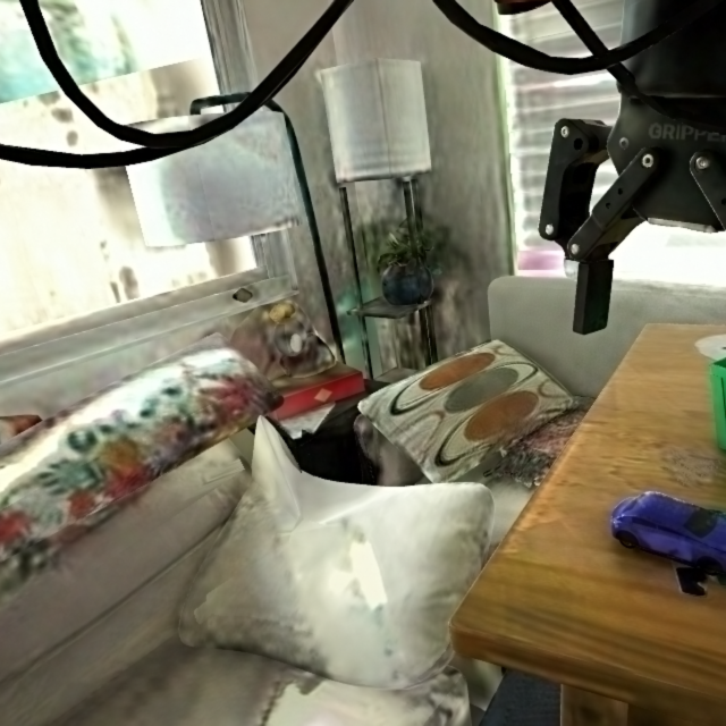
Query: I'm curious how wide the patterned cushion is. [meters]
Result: 0.27 metres
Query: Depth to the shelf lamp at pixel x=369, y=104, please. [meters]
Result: 1.82 metres
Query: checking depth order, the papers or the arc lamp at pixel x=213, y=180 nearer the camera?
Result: the arc lamp
